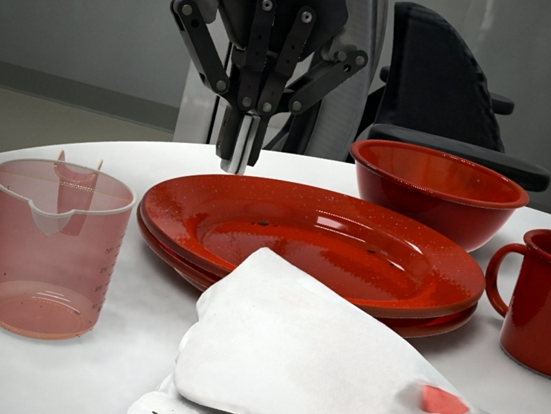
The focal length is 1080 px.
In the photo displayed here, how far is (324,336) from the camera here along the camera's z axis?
56.6 centimetres

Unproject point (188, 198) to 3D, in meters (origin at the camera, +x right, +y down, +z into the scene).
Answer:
(-0.067, -0.006, 0.832)

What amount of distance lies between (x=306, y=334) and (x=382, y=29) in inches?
56.93

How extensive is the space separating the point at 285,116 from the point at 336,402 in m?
1.611

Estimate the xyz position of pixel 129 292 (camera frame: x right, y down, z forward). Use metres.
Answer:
(-0.095, 0.056, 0.703)

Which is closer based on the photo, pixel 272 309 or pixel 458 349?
pixel 272 309

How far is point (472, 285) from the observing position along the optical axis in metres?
0.774

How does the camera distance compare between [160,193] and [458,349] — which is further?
[160,193]

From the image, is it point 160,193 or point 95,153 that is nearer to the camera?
point 160,193

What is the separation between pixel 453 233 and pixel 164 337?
0.343 m

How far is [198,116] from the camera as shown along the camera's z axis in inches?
83.94

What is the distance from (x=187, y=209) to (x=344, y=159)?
2.413 ft

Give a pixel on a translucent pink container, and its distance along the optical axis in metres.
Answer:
(57, 246), 0.579 metres

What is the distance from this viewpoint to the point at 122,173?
0.939m

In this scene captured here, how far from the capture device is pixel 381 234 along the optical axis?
87.5 cm

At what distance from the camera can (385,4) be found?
1937 millimetres

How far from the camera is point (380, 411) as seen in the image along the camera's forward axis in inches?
20.57

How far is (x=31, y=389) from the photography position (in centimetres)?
55.8

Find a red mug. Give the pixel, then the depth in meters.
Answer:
(549, 301), 0.727 meters
